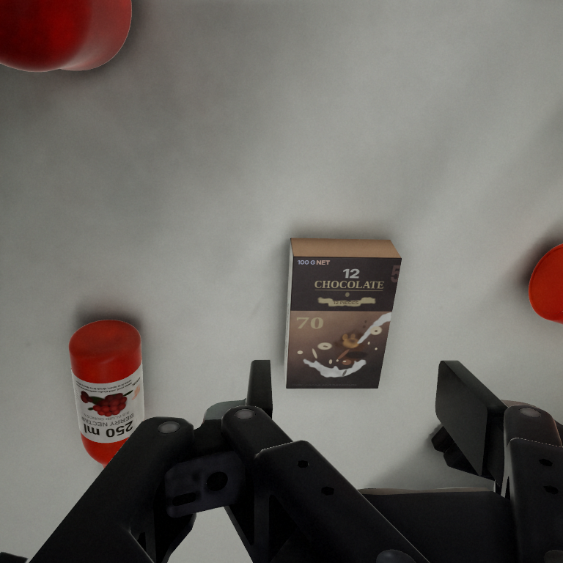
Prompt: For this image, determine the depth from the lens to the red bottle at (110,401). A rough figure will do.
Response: 21 centimetres.

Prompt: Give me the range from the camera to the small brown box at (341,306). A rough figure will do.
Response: 21 centimetres.

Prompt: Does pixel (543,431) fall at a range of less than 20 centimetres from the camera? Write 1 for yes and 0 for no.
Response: 1

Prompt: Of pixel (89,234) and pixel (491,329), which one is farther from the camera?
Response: Pixel (491,329).

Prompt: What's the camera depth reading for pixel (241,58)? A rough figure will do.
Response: 17 centimetres.

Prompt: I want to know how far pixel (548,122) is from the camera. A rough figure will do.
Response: 19 centimetres.

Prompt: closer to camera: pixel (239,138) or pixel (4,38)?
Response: Pixel (4,38).

